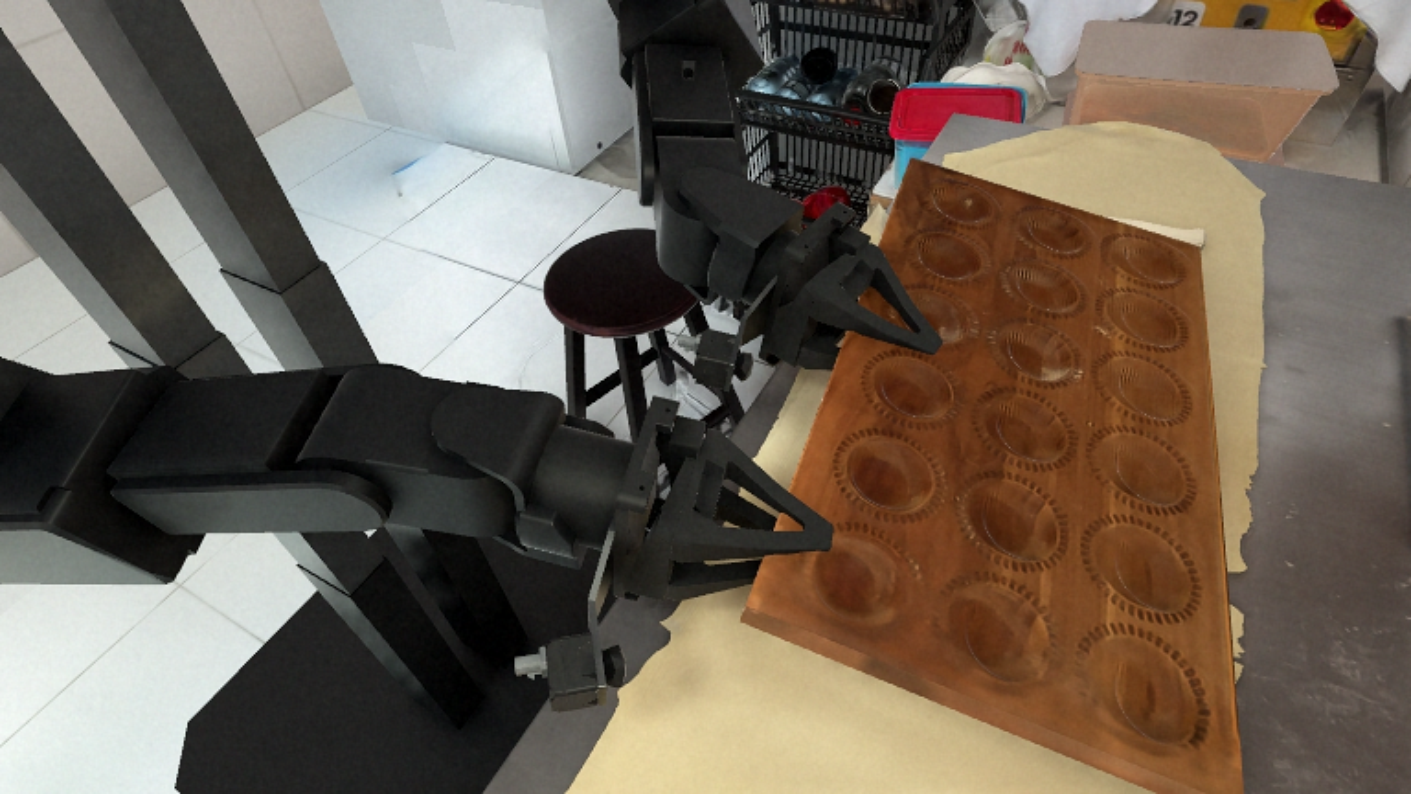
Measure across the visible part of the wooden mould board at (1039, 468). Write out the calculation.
Physical size ≈ 22.3 cm
Edges: (825, 390), (1225, 537)
Size in the image = √((1225 - 825)² + (537 - 390)²) = 426 px
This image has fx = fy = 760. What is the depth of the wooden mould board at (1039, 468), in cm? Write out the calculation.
Distance from the camera = focal length × physical size / size in the image = 760 × 22.3 / 426 = 39.8 cm
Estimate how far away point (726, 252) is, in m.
0.48
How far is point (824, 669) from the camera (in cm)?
39.7
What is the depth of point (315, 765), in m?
0.98
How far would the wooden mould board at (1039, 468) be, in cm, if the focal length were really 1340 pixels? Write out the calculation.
Distance from the camera = focal length × physical size / size in the image = 1340 × 22.3 / 426 = 70.1 cm
